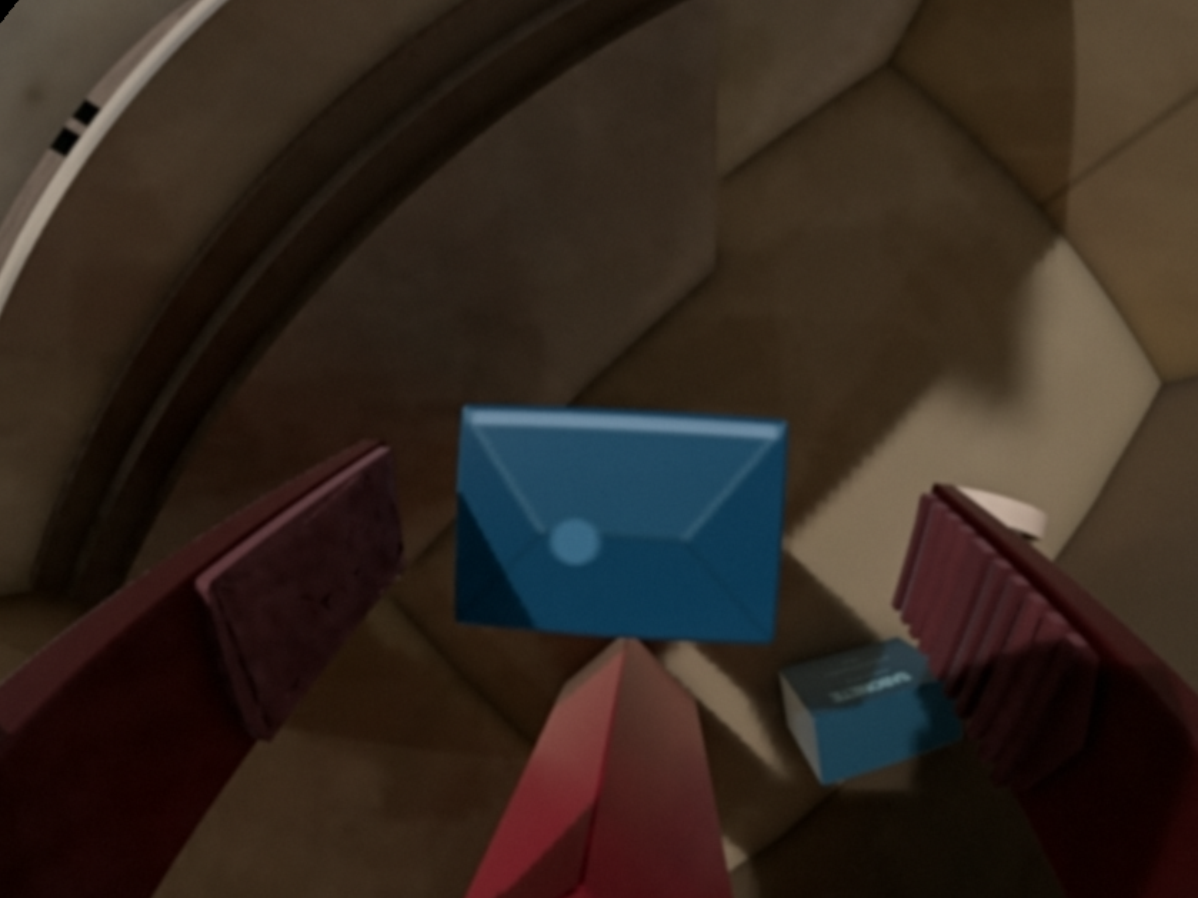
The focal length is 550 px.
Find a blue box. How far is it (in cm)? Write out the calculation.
Pixel: (601, 540)
Edges: (457, 514), (782, 532)
Apparent size = √((782 - 457)² + (532 - 514)²) = 325 px
True size ≈ 5.5 cm
Depth = focal length × true size / apparent size = 550 × 5.5 / 325 = 9.3 cm
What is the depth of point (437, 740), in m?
0.216
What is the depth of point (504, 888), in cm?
10.0
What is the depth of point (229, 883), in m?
0.088
